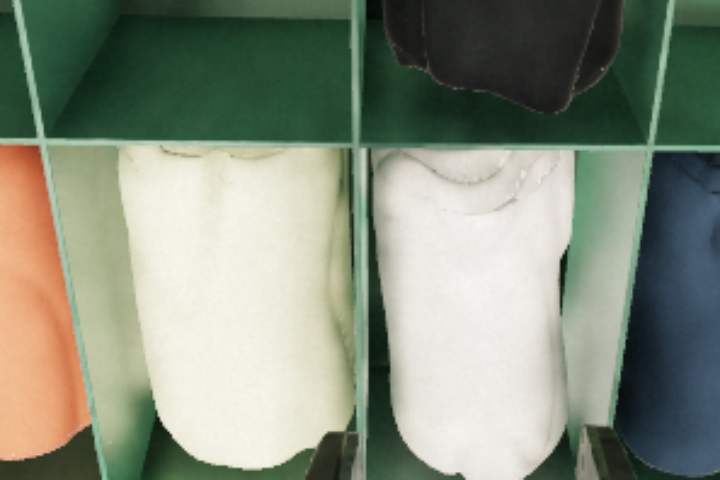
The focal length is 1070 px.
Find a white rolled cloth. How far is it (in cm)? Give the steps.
Location: (449, 364)
Edges: (385, 316), (559, 316)
Size in pixels = 559 - 385 = 174 px
Real size ~ 4.3 cm
Distance = focal length * real size / size in pixels = 1070 * 4.3 / 174 = 26.4 cm
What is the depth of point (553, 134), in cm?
21.2
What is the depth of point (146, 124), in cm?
20.9
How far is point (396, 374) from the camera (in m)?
0.275
